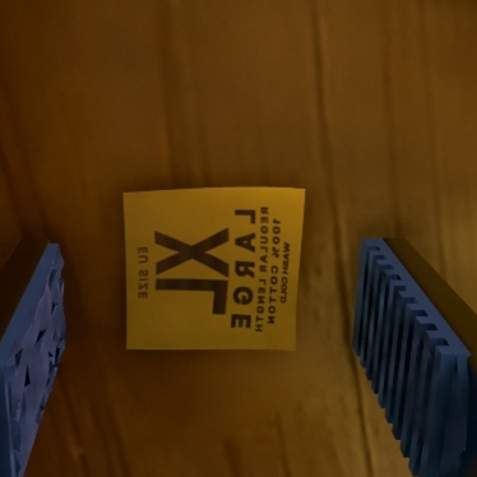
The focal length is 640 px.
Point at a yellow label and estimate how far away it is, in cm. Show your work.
Location: (179, 264)
Edge pixels: (126, 267), (299, 268)
Apparent span = √((299 - 126)² + (268 - 267)²) = 173 px
Physical span ≈ 3.8 cm
Distance from the camera = focal length · physical span / apparent span = 640 · 3.8 / 173 = 14.1 cm
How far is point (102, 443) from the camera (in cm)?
15.4
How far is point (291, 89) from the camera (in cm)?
12.9
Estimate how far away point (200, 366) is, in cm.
14.8
